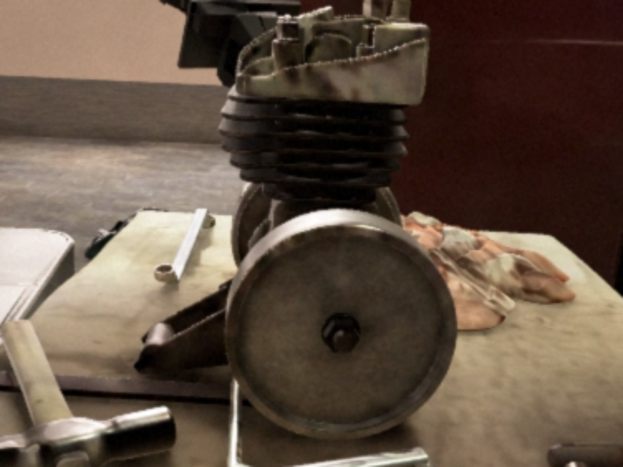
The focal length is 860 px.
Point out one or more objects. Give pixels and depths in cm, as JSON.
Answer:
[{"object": "wooden handled hammer", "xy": [78, 442], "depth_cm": 42.5}, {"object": "small metal engine", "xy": [342, 310], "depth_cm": 47.0}, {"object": "dark flat metal bar", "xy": [184, 393], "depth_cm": 51.9}]

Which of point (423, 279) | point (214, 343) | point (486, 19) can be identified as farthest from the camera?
point (486, 19)

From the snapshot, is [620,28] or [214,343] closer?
[214,343]

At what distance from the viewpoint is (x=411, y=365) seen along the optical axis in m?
0.48

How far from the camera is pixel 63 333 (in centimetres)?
60.3

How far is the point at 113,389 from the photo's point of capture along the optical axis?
517 millimetres

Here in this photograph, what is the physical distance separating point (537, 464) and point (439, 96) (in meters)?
0.69

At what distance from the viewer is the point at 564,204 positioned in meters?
1.14

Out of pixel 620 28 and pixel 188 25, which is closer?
pixel 188 25

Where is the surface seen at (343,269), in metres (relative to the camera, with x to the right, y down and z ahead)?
(0.017, 0.019, 0.463)

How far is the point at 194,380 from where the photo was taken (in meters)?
0.55

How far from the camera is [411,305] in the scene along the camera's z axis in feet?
1.55

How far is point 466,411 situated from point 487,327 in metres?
0.13

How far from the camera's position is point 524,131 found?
1113mm

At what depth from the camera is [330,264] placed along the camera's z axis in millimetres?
461

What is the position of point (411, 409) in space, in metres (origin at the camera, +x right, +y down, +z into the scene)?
(0.056, 0.098, 0.482)

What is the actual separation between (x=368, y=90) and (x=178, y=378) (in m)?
0.22

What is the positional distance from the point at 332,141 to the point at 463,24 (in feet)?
2.05
